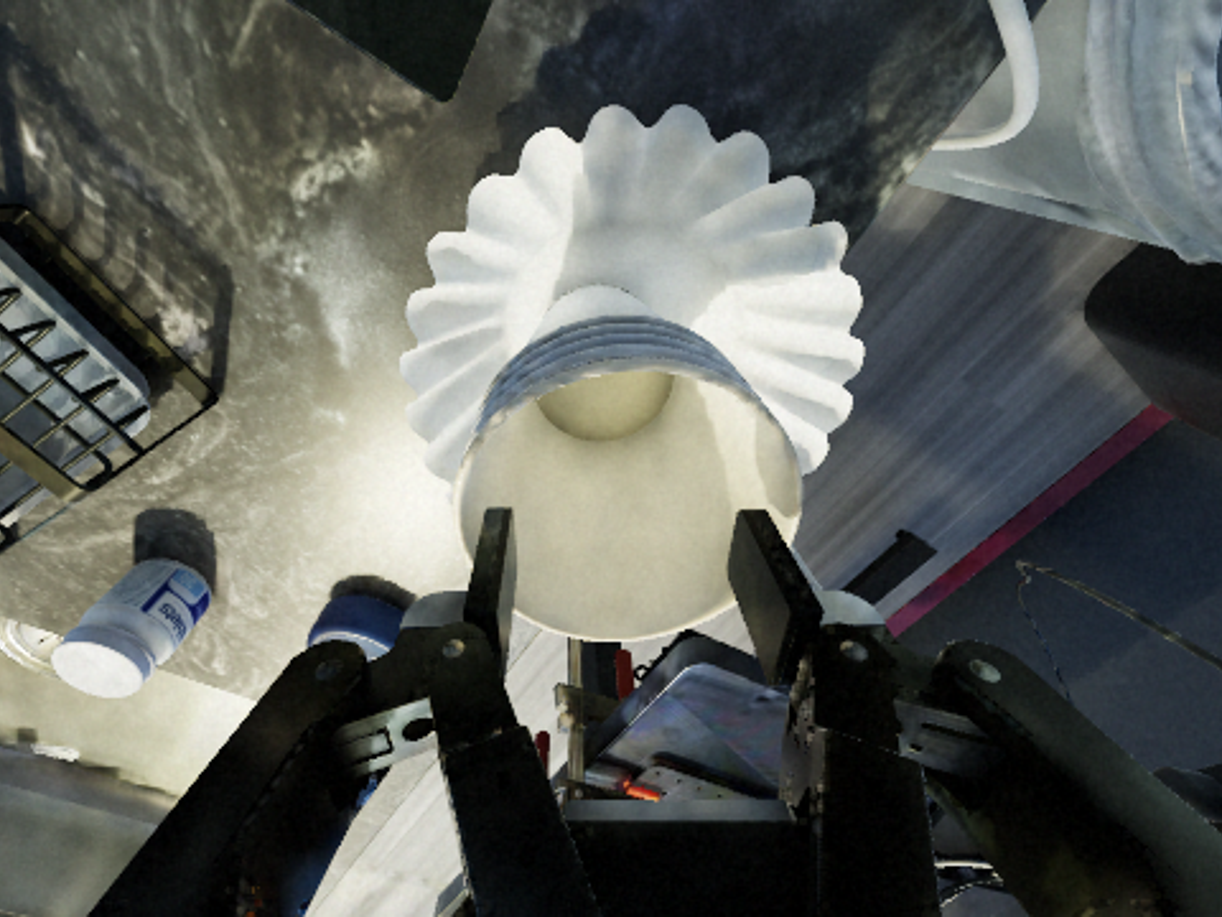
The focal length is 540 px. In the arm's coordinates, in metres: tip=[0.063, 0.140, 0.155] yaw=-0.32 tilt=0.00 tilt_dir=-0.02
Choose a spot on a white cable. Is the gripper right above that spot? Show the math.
White cable: at (1022, 113)
Going straight down, the gripper lands at: (601, 387)
Gap right in the image ≈ 0.176 m
Gap up in the image ≈ 0.101 m
Image right, in the arm's axes = (cos(yaw), sin(yaw)) = (cos(-0.32), sin(-0.32)) = (0.949, -0.315)
Image up, in the arm's axes = (-sin(yaw), cos(yaw)) = (0.315, 0.949)
Move = gap right · image right + gap up · image up = 0.176 · (0.949, -0.315) + 0.101 · (0.315, 0.949) = (0.199, 0.040) m
Goal = tip + move = (0.063, 0.140) + (0.199, 0.040) = (0.262, 0.180) m
Length of the move = √(0.199² + 0.040²) = 0.203 m
Lined up (within 0.02 m)? 0.203 ≥ 0.02, so no
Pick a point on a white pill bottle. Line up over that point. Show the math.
White pill bottle: at (164, 594)
Going straight down, the gripper lands at: (601, 387)
Gap right in the image ≈ -0.246 m
Gap up in the image ≈ -0.135 m
Image right, in the arm's axes = (cos(yaw), sin(yaw)) = (cos(-0.32), sin(-0.32)) = (0.949, -0.315)
Image up, in the arm's axes = (-sin(yaw), cos(yaw)) = (0.315, 0.949)
Move = gap right · image right + gap up · image up = -0.246 · (0.949, -0.315) + (-0.135) · (0.315, 0.949) = (-0.276, -0.051) m
Goal = tip + move = (0.063, 0.140) + (-0.276, -0.051) = (-0.213, 0.089) m
Length of the move = √((-0.276)² + (-0.051)²) = 0.281 m
Already lined up (within 0.02 m)? 0.281 ≥ 0.02, so no
